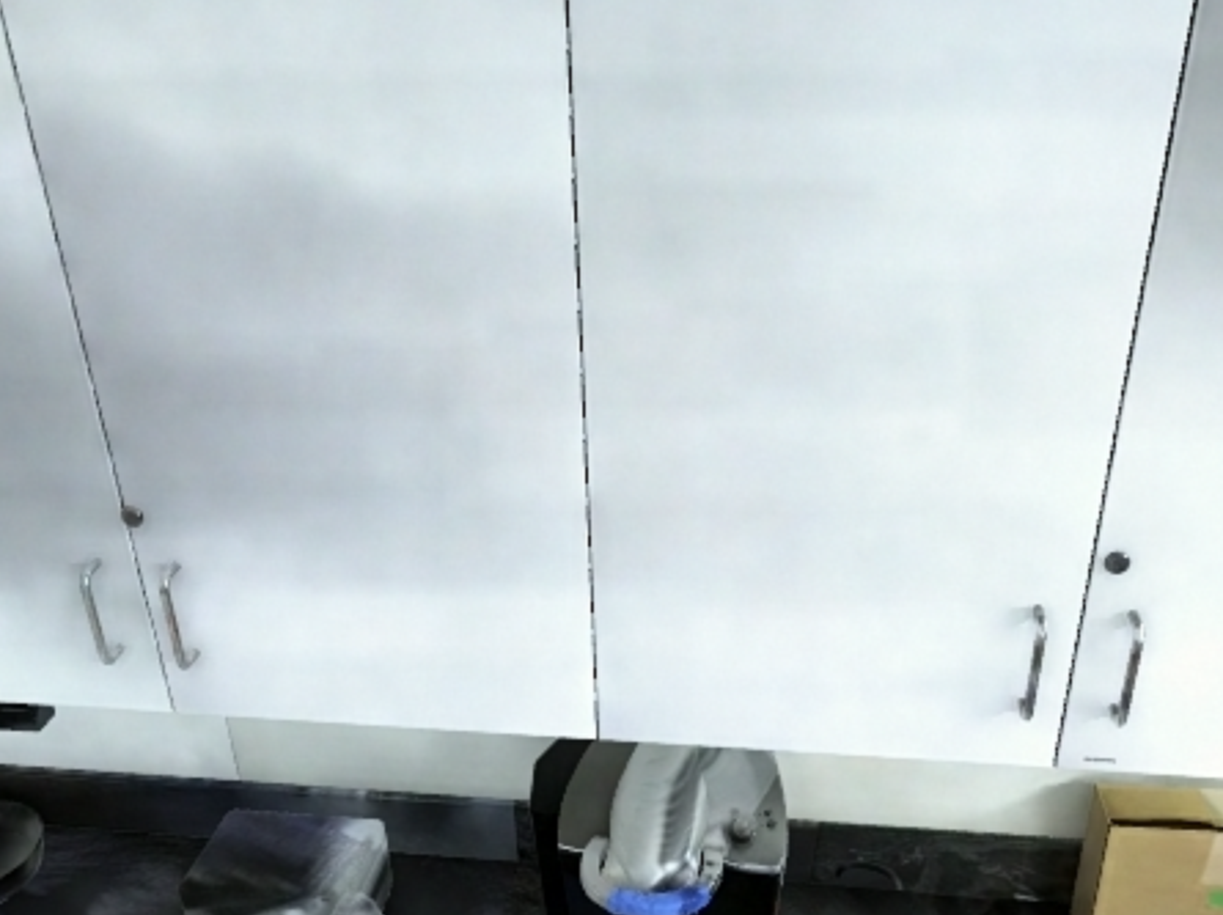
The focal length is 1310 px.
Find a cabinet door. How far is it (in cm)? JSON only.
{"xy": [897, 430], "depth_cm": 111.5}
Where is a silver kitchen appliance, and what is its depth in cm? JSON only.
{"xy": [317, 891], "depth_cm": 161.6}
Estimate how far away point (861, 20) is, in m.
0.956
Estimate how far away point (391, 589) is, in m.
1.272
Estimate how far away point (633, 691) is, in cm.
129.4
